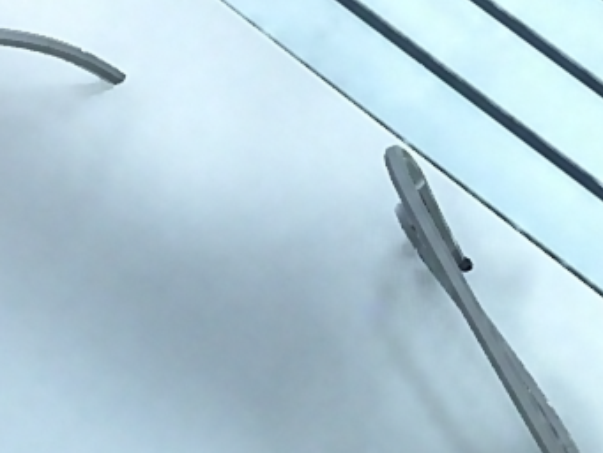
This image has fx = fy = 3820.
Q: What distance separates the surface at (389, 126) from the camera? Use a full sentence.
A: Judging by eye, the surface at (389, 126) is 113.2 cm from the camera.
Q: Which is nearer in depth, the surface at (363, 363) or the surface at (496, 200)? Use a full sentence.
A: In the comparison between the surface at (363, 363) and the surface at (496, 200), the closer to the camera is the surface at (363, 363).
Q: Work out how far the surface at (365, 151) is from the camera's viewpoint. Answer in a sentence.
A: The distance between the camera and the surface at (365, 151) comes out to 98.5 cm.
Q: how much farther is the surface at (586, 22) compared to the surface at (105, 239)
Use a full sentence.
A: Compared with the surface at (105, 239), the surface at (586, 22) is farther from the lens by 19.5 cm.
